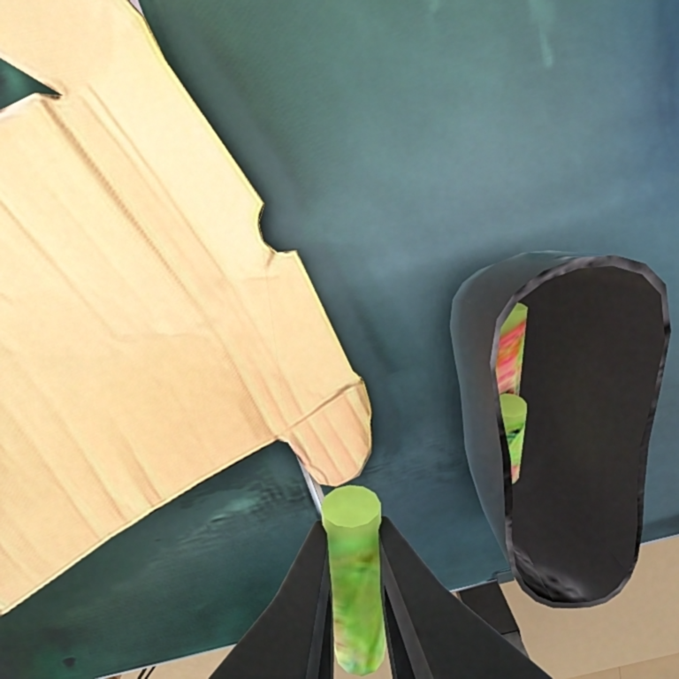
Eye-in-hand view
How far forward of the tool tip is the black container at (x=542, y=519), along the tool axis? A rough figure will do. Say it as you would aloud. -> seven centimetres
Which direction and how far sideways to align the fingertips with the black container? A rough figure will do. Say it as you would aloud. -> right by ten centimetres
